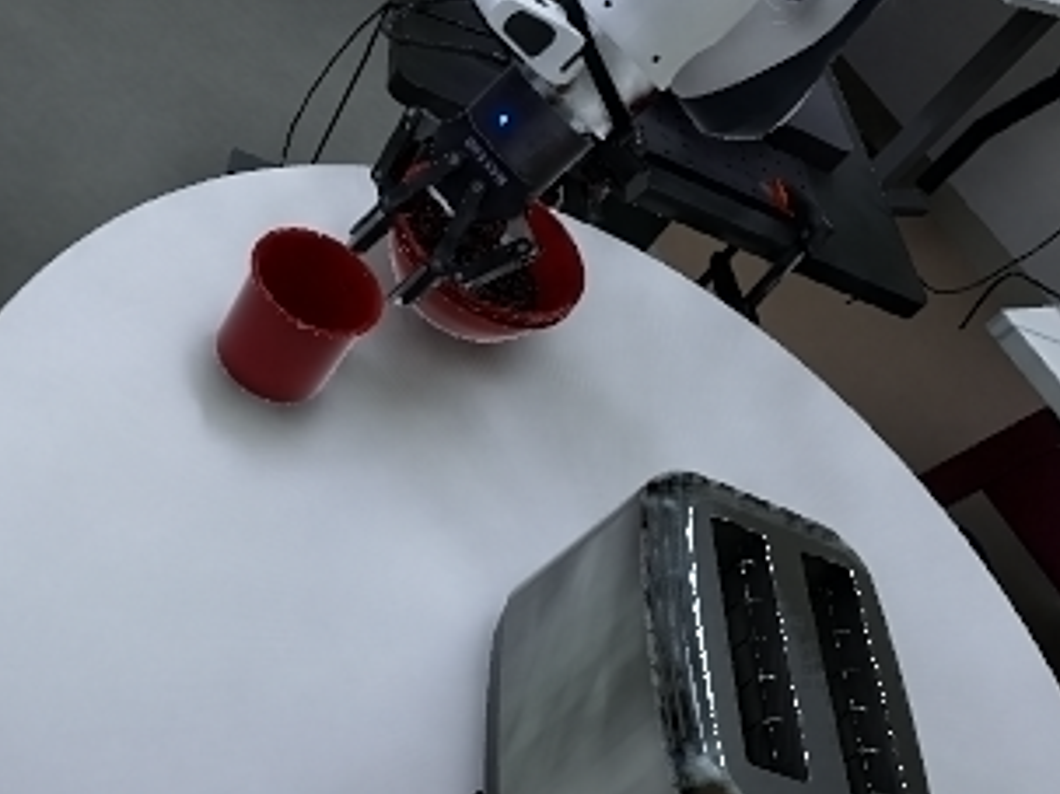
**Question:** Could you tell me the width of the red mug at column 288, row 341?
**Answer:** 3.1 inches

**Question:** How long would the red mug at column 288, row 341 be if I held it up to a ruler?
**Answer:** 4.5 inches

